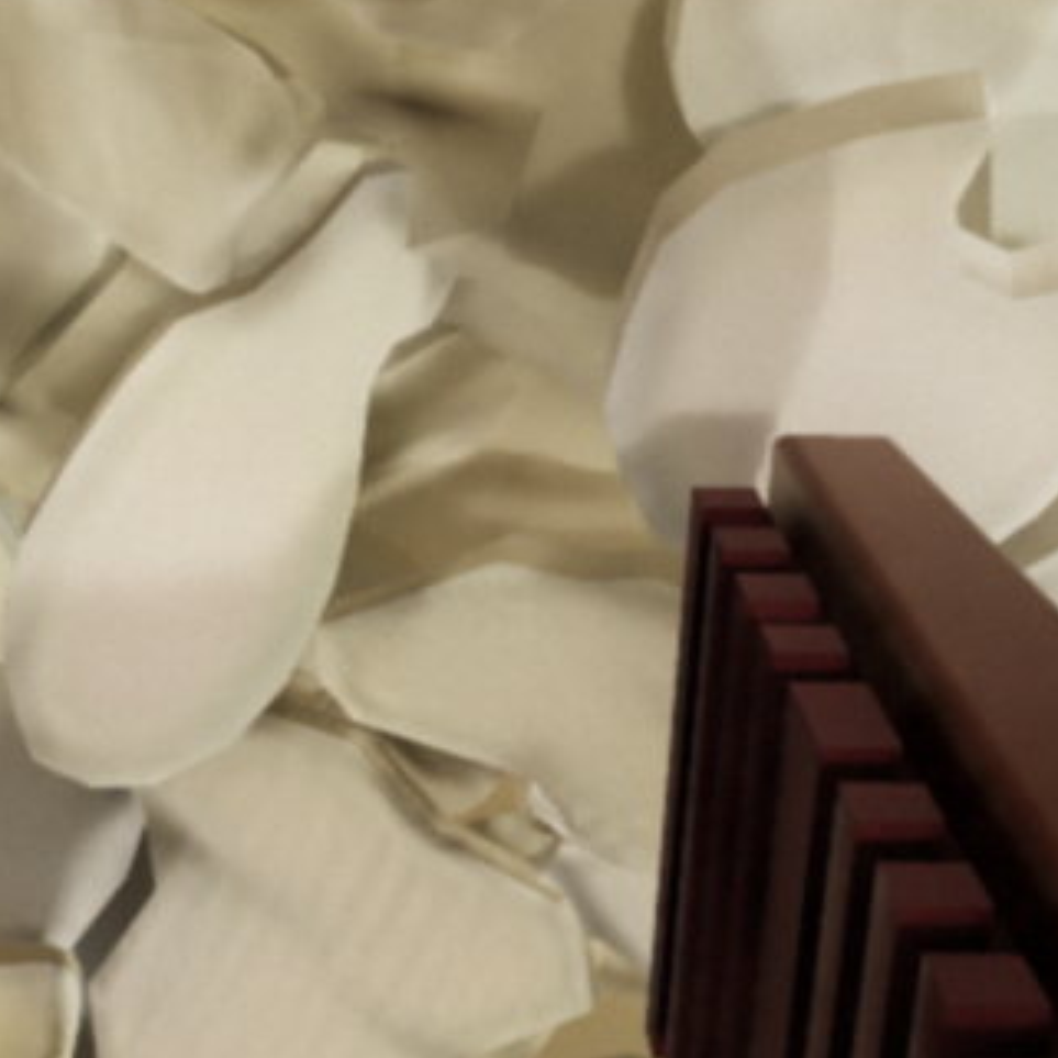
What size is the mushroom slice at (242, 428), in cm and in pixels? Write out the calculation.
Physical span ≈ 3.4 cm
Edge pixels: (68, 777), (378, 158)
Span in the image = sqrt((378 - 68)^2 + (777 - 158)^2) = 692 px
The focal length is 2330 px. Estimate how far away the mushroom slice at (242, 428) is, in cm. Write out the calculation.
Distance = focal length * physical span / span in the image = 2330 * 3.4 / 692 = 11.4 cm
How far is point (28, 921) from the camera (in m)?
0.161
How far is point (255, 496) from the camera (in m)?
0.116
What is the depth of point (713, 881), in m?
0.069
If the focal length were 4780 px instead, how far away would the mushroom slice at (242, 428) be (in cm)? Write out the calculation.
Distance = focal length * physical span / span in the image = 4780 * 3.4 / 692 = 23.5 cm
